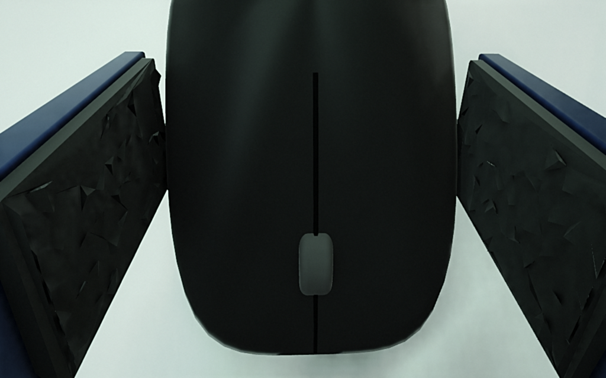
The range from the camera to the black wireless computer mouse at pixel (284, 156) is 74mm.
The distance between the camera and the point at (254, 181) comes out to 75mm.
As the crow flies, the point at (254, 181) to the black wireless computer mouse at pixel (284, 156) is 7mm.
